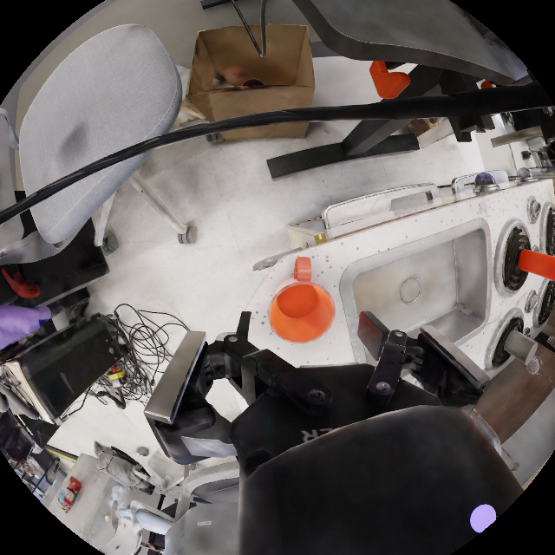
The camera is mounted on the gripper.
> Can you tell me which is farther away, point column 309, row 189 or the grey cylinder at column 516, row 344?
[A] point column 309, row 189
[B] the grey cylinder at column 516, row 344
A
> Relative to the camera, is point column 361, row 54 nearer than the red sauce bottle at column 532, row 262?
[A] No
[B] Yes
B
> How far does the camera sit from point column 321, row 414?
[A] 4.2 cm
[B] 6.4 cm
B
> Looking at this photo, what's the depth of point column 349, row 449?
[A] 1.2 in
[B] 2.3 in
A
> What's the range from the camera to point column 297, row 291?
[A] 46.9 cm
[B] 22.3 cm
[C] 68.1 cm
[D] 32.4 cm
B
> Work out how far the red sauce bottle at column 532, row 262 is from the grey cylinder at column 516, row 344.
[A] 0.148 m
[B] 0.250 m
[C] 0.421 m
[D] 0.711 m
A
